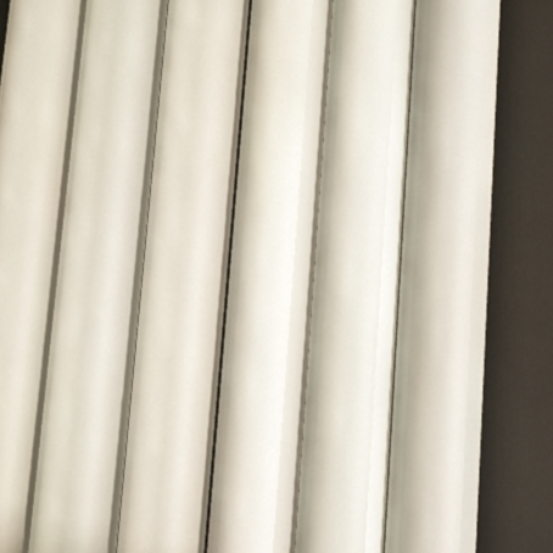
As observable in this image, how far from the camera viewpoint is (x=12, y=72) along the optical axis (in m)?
0.103

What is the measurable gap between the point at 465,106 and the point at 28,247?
0.052m

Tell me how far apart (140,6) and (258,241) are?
0.032 metres

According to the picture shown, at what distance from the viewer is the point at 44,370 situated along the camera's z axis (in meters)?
0.102

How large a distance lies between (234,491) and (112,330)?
2.2 cm

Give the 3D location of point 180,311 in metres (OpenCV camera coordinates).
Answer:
(-0.011, 0.004, 0.096)

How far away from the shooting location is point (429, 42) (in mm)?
97

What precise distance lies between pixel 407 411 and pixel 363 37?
0.042 meters

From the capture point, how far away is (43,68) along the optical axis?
0.103 m

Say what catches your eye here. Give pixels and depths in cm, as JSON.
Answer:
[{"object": "white pole", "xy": [442, 497], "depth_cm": 9.0}]

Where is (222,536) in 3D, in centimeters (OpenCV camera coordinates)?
(-0.6, 2.8, 9.3)

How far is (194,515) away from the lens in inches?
3.76

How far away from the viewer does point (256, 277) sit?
9.6 cm

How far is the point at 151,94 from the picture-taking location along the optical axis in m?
0.104

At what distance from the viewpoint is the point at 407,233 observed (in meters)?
0.096
